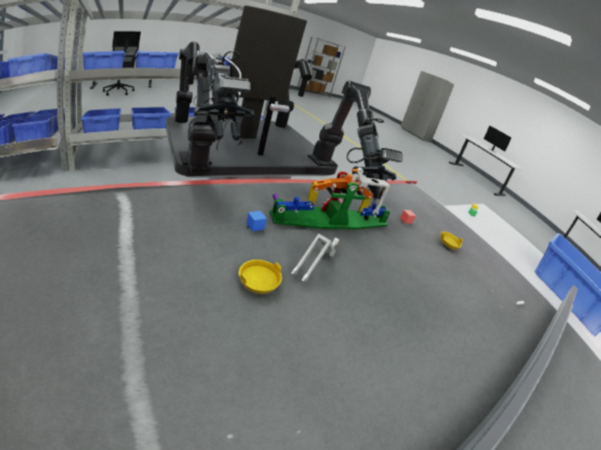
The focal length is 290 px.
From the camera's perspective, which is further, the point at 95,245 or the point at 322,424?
the point at 95,245

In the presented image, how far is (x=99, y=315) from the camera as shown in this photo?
40.3 cm

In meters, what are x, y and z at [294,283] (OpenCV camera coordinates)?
(-0.013, 0.125, 0.607)

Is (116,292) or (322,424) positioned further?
(116,292)

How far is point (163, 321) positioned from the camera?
44.3cm

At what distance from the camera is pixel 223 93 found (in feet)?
2.199

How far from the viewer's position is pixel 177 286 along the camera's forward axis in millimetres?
514

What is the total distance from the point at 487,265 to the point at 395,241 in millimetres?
397

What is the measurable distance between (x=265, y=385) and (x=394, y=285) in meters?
0.417

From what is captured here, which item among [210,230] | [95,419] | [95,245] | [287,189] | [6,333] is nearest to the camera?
[95,419]

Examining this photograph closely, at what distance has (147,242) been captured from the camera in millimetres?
584

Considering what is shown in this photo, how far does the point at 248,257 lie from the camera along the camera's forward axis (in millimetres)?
638

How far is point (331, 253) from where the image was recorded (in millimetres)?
688

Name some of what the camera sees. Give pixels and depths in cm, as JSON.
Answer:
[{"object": "pan", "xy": [257, 278], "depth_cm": 57.4}, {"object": "long grey bar", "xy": [510, 408], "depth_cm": 33.9}, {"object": "white toy", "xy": [362, 180], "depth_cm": 79.0}, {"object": "lever", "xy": [290, 204], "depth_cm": 76.7}]

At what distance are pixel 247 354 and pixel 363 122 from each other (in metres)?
0.780

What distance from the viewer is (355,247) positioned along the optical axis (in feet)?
2.558

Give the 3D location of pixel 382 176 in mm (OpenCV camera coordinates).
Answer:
(253, -149, 859)

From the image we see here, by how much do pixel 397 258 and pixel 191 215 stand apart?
1.888 feet
